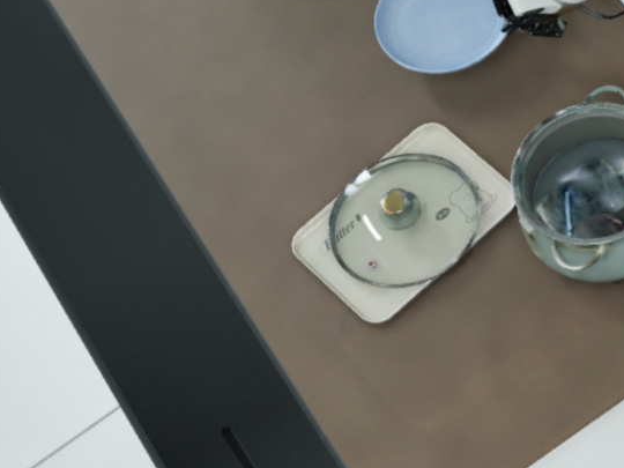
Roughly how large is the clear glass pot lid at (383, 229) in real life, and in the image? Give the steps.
Real span ≈ 23.6 cm
Opposite edges: (333, 255), (474, 185)
Apparent span = √((474 - 333)² + (255 - 185)²) = 157 px
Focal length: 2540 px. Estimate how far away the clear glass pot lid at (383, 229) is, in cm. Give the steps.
Depth = focal length · real span / apparent span = 2540 · 23.6 / 157 = 381.8 cm
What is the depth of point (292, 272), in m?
3.836
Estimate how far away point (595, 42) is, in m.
3.956
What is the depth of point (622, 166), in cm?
375.1
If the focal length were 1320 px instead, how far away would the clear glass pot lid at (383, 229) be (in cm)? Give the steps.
Depth = focal length · real span / apparent span = 1320 · 23.6 / 157 = 198.4 cm
